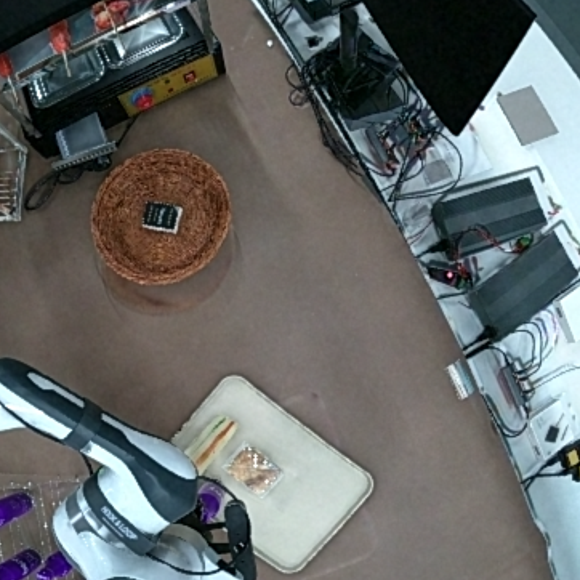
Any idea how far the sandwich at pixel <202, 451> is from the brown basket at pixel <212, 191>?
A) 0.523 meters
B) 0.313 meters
A)
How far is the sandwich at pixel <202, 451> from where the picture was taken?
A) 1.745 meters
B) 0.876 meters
B)
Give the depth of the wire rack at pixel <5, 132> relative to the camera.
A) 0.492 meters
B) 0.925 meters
B)
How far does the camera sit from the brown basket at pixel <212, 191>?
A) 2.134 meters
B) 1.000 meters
B)
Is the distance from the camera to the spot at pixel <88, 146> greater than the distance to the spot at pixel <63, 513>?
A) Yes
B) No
A)
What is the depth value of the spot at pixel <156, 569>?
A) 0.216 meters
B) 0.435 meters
B)
